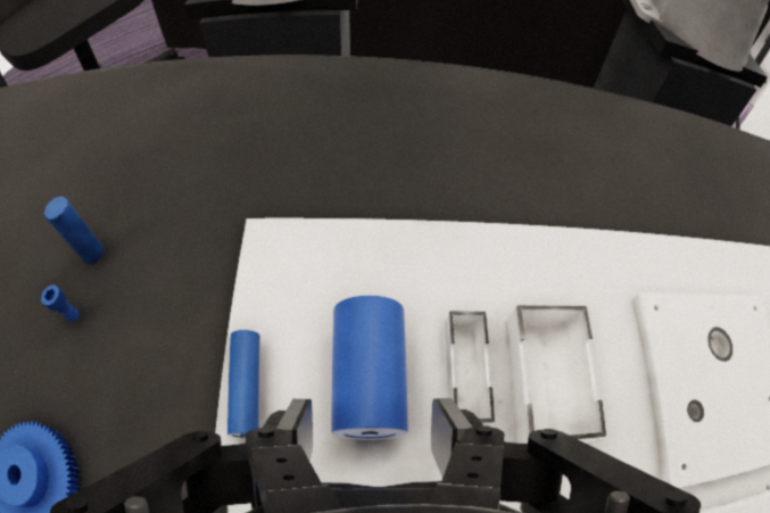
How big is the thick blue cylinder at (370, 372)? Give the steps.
Real size ≈ 6.2 cm
Opposite edges: (370, 296), (370, 440)
Size in pixels = 440 − 296 = 144 px
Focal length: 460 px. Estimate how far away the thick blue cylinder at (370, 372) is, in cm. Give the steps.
Depth = focal length × real size / size in pixels = 460 × 6.2 / 144 = 19.8 cm
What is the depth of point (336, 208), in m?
0.269
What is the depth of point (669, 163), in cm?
29.6
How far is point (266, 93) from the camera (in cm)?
32.0
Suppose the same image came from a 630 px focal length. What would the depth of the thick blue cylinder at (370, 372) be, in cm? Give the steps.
Depth = focal length × real size / size in pixels = 630 × 6.2 / 144 = 27.1 cm
